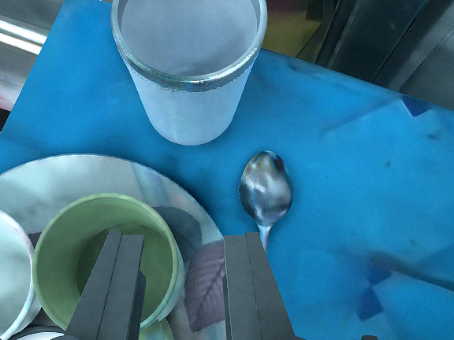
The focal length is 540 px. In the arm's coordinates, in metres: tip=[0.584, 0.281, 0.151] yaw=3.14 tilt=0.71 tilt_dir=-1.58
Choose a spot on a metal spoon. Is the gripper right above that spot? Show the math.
Metal spoon: at (272, 183)
Going straight down, the gripper lands at: (189, 294)
Error right in the picture ~ 0.063 m
Error up in the picture ~ 0.082 m
Picture right, in the arm's axes = (cos(yaw), sin(yaw)) = (cos(3.14), sin(3.14)) = (-1.000, 0.002)
Picture up, in the arm's axes = (-sin(yaw), cos(yaw)) = (-0.002, -1.000)
Move = error right * picture right + error up * picture up = 0.063 * (-1.000, 0.002) + 0.082 * (-0.002, -1.000) = (-0.063, -0.082) m
Goal = tip + move = (0.584, 0.281) + (-0.063, -0.082) = (0.521, 0.199) m
Length of the move = sqrt((-0.063)**2 + (-0.082)**2) = 0.103 m
Lined up (within 0.02 m)? 0.103 >= 0.02, so no
